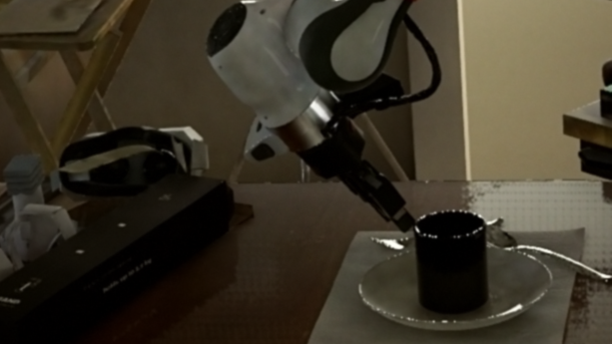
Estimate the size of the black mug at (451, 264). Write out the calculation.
True span ≈ 12.2 cm
Endpoints: (449, 211), (453, 313)
Span in pixels = √((453 − 449)² + (313 − 211)²) = 102 px
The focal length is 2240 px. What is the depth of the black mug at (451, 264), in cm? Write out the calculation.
Distance from the camera = focal length × true span ÷ span in pixels = 2240 × 12.2 ÷ 102 = 267.9 cm
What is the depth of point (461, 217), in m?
2.551
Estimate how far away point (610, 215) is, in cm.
277.4
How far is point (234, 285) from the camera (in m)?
2.674
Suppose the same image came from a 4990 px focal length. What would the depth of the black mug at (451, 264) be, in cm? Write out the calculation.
Distance from the camera = focal length × true span ÷ span in pixels = 4990 × 12.2 ÷ 102 = 596.8 cm
